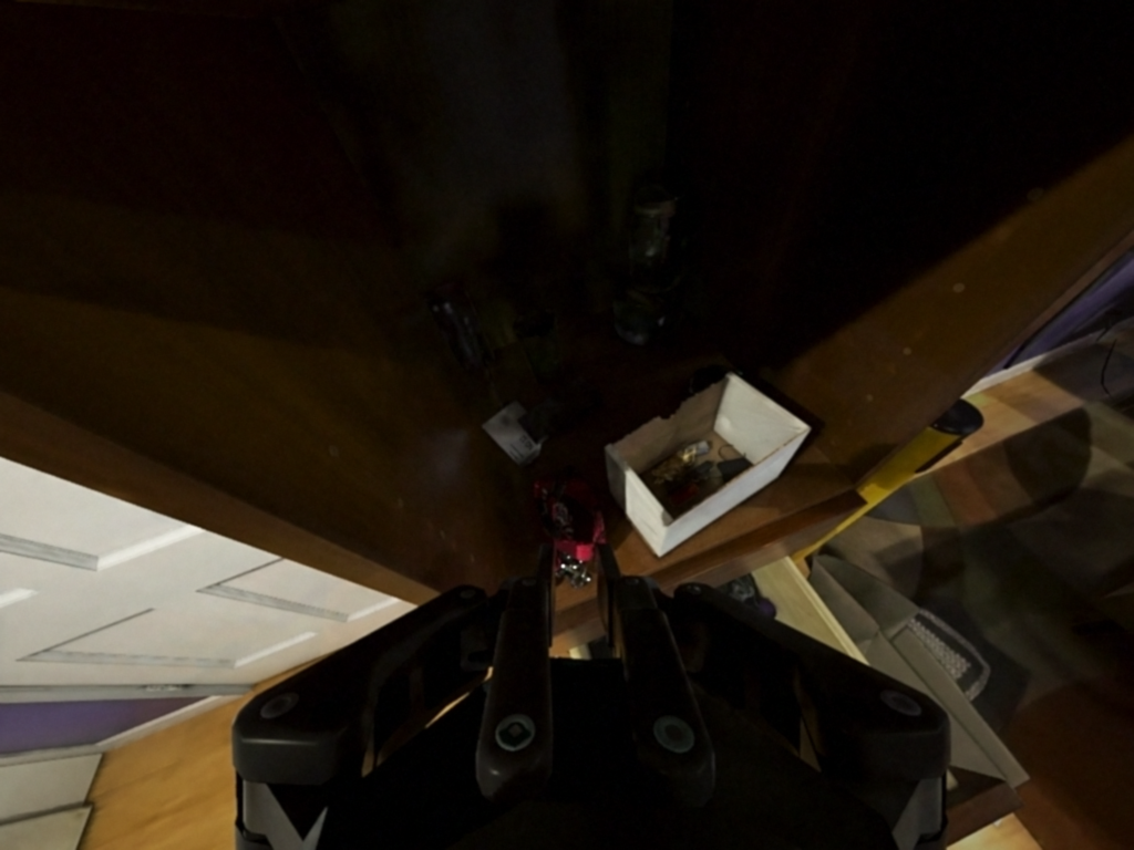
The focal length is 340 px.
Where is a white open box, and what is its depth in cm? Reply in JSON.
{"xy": [658, 438], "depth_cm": 32.9}
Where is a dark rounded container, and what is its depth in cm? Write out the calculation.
Pixel: (638, 307)
Opposite edges: (613, 306), (683, 315)
Apparent size = √((683 − 613)² + (315 − 306)²) = 71 px
True size ≈ 9.4 cm
Distance from the camera = focal length × true size / apparent size = 340 × 9.4 / 71 = 45.0 cm
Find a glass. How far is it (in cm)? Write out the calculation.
Pixel: (527, 325)
Opposite edges: (532, 310), (543, 384)
Apparent size = √((543 − 532)² + (384 − 310)²) = 75 px
True size ≈ 9.6 cm
Distance from the camera = focal length × true size / apparent size = 340 × 9.6 / 75 = 43.5 cm
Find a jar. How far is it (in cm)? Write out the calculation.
Pixel: (651, 207)
Opposite edges: (629, 237), (687, 237)
Apparent size = 687 − 629 = 58 px
True size ≈ 6.7 cm
Distance from the camera = focal length × true size / apparent size = 340 × 6.7 / 58 = 39.3 cm
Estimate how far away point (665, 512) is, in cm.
24.6
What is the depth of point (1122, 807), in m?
0.827
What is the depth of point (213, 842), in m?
1.060
